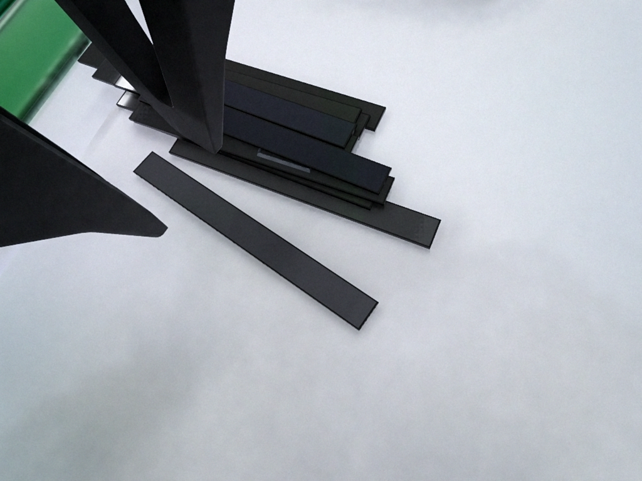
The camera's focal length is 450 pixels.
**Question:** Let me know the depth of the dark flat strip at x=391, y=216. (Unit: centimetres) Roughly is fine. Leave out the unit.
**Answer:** 13

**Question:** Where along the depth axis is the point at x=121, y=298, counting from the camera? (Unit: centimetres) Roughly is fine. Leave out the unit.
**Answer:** 13

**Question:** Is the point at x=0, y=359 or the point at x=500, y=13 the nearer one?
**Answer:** point at x=0, y=359

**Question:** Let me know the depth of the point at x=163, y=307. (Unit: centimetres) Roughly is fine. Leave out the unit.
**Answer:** 12

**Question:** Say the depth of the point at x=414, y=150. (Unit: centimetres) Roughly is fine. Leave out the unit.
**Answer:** 13

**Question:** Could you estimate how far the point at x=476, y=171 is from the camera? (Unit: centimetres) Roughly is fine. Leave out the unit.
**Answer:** 13

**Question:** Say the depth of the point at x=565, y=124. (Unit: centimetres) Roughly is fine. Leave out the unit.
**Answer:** 13

